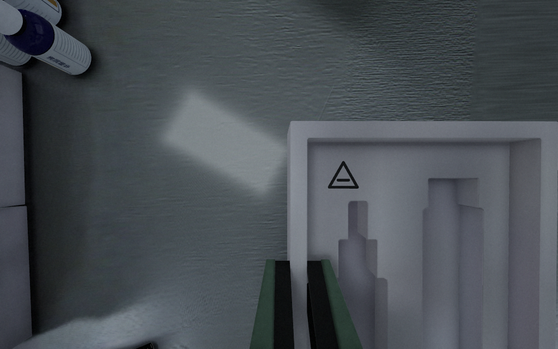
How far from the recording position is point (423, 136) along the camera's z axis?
12.8 cm

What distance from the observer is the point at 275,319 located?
10.3cm

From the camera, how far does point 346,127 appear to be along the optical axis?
0.13 m

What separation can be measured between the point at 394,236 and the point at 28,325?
35.5cm

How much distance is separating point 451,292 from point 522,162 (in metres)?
0.09

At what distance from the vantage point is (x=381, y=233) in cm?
14.6

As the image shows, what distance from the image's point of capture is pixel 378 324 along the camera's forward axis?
15.9 centimetres

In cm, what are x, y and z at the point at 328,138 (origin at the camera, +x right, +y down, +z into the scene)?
(2.5, -1.8, 12.8)

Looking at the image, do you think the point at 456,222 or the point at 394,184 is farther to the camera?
the point at 456,222

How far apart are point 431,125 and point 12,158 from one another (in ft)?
1.17

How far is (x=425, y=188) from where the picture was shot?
14.6cm

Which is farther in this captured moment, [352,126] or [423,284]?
[423,284]

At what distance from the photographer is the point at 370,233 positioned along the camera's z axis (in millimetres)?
146

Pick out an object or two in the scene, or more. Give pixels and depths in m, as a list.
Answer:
- small dropper bottle (31, 41): 0.203 m

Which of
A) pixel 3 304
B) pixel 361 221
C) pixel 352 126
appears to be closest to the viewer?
pixel 352 126

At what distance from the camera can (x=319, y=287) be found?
0.12 metres

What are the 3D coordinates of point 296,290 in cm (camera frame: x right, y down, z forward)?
(0.9, 5.8, 12.8)

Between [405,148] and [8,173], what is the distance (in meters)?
0.35
